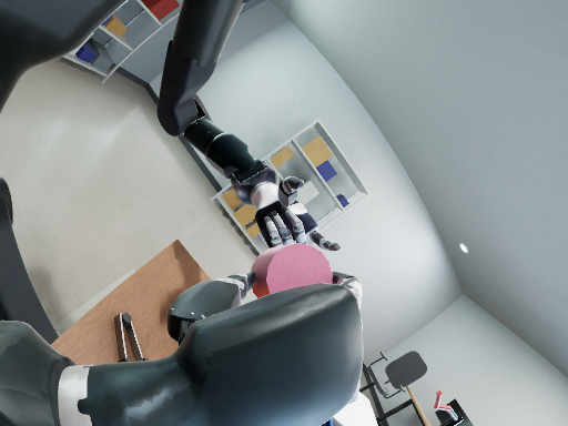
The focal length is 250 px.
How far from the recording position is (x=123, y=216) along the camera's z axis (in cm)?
142.4

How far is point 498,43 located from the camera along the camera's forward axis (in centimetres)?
88.8

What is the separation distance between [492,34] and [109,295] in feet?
6.789

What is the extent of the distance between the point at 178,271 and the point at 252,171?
0.238 m

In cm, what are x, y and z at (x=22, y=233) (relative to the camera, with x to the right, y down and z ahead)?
(-111.7, 8.8, 64.3)

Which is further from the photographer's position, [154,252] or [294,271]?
[154,252]

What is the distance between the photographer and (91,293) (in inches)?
34.13

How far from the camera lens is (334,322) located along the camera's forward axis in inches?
4.18

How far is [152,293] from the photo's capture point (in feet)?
1.109

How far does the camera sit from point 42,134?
971mm

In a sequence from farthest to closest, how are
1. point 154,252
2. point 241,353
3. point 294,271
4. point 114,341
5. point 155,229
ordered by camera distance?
point 155,229
point 154,252
point 114,341
point 294,271
point 241,353

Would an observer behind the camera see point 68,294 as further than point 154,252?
No

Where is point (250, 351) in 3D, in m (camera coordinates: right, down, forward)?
(-0.012, 0.048, 0.078)

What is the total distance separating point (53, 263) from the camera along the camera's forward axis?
0.747m

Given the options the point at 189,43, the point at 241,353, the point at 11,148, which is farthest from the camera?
the point at 11,148

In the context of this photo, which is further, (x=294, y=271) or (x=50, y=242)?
(x=50, y=242)

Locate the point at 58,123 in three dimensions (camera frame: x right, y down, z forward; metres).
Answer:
(-1.568, -0.620, 1.149)

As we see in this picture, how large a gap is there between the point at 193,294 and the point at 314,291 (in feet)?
0.217

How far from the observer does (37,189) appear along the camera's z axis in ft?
2.676

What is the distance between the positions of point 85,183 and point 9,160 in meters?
0.562

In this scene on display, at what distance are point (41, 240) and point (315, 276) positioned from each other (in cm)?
123.5

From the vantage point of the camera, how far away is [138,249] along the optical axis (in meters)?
1.384

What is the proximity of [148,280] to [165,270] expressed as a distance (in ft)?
0.195
